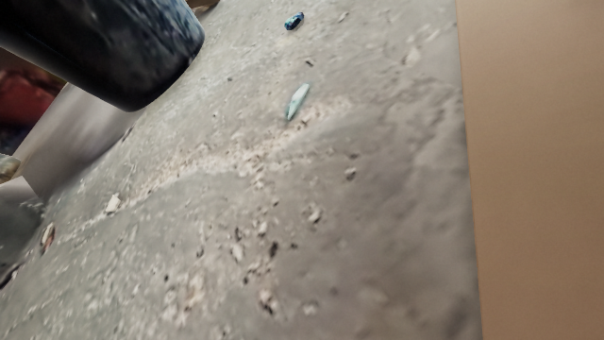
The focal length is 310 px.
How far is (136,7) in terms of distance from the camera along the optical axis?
550 mm

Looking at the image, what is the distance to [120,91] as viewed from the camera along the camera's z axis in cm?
62.4

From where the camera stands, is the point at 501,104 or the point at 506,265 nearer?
the point at 506,265

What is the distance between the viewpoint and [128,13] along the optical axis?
546 millimetres

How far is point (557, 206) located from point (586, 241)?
0.061 feet

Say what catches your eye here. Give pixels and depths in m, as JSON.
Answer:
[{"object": "pale cyan scrap", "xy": [300, 95], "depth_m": 0.352}]

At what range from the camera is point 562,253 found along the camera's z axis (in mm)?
135

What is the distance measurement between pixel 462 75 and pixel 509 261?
133 mm

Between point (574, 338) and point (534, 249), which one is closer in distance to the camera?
point (574, 338)

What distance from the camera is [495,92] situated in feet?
0.646

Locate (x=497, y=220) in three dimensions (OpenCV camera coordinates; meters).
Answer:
(0.097, 0.025, 0.156)

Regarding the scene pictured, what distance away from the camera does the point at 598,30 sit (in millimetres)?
182

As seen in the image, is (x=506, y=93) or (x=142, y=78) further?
(x=142, y=78)

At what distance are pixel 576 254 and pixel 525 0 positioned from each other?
18.9 cm

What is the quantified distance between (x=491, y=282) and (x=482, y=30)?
184 mm

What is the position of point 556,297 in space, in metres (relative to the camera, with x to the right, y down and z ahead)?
(0.104, 0.052, 0.128)

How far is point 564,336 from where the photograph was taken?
0.121m

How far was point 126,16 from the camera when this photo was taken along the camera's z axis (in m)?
0.545
